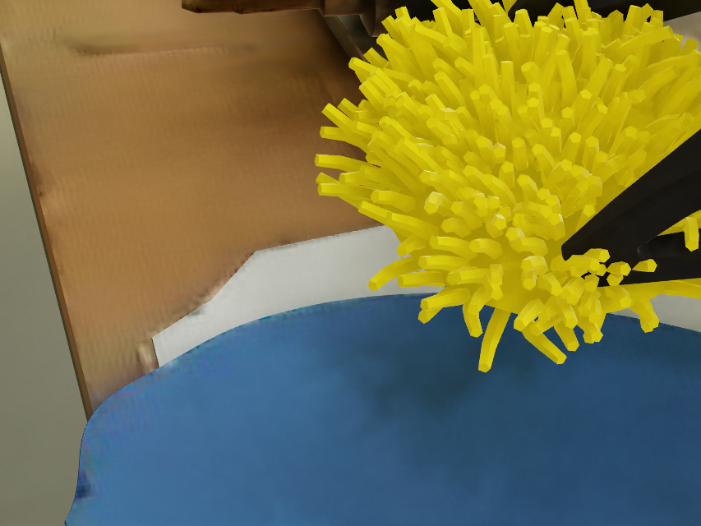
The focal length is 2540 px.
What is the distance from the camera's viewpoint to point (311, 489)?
573 mm

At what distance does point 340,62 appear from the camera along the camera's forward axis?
661 mm

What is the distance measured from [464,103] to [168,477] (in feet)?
0.355

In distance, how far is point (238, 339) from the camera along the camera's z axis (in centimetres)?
59.9

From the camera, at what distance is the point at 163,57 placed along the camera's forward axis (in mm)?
662

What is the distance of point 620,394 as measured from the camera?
590 mm

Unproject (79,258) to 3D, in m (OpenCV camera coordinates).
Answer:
(-0.066, -0.001, 0.620)

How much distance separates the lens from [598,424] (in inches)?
23.02

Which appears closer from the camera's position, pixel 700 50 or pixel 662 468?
pixel 662 468

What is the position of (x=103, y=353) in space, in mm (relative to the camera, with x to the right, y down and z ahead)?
(-59, 22, 603)

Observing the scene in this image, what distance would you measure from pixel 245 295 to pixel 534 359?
0.235 feet

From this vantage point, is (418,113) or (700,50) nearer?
(418,113)

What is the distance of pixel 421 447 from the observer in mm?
580

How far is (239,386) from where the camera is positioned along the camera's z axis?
0.591 metres

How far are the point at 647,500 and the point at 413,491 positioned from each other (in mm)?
53

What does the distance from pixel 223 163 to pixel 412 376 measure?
83 millimetres

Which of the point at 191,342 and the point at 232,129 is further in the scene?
the point at 232,129
